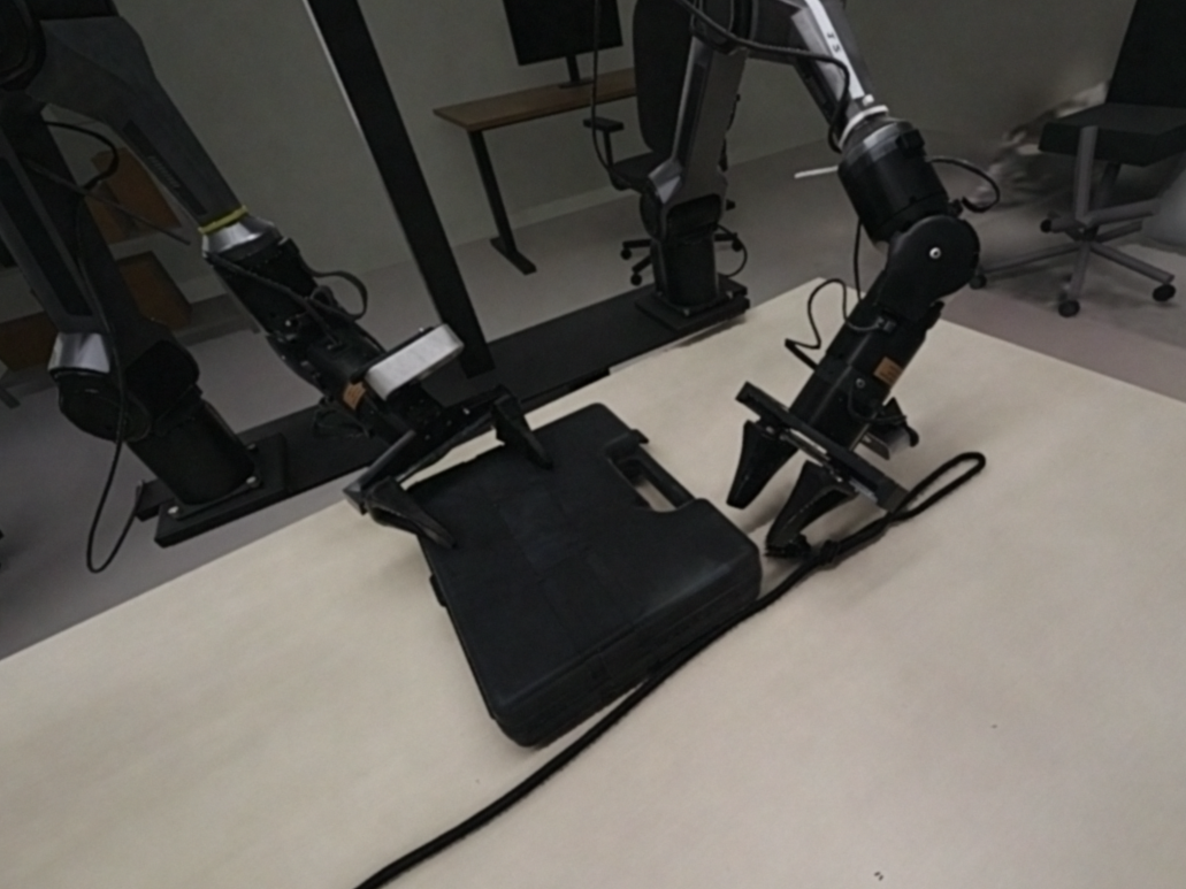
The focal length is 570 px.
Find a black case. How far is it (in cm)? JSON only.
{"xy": [530, 598], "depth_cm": 41.0}
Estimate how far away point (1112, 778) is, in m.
0.335
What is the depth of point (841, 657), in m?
0.412
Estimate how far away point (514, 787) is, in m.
0.364
